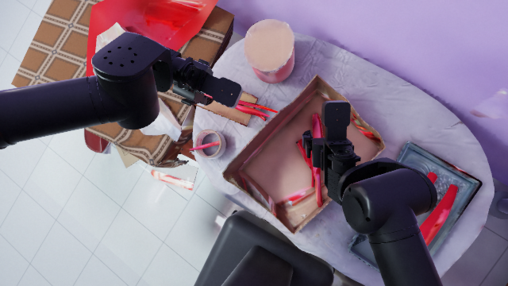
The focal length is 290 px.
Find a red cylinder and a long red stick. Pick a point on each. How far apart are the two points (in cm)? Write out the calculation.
Red cylinder: at (275, 38), depth ≈ 74.1 cm
Long red stick: at (317, 170), depth ≈ 77.7 cm
Offset in the image plane ≈ 36.3 cm
Depth offset = 77.7 - 74.1 = 3.6 cm
Total distance = √(offset in the image plane² + depth offset²) = √(36.3² + 3.6²) = 36.5 cm
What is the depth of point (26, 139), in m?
0.410
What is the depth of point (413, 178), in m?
0.434
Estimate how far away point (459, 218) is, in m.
0.705
